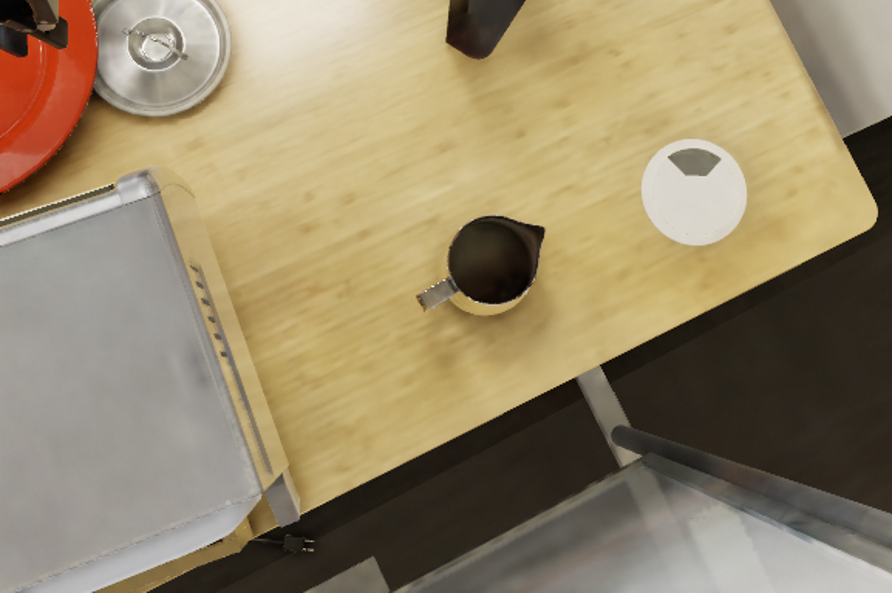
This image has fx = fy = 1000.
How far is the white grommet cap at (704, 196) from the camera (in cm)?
85.9
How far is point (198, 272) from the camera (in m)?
0.621
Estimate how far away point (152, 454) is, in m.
0.539
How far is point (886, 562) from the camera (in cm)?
68.3
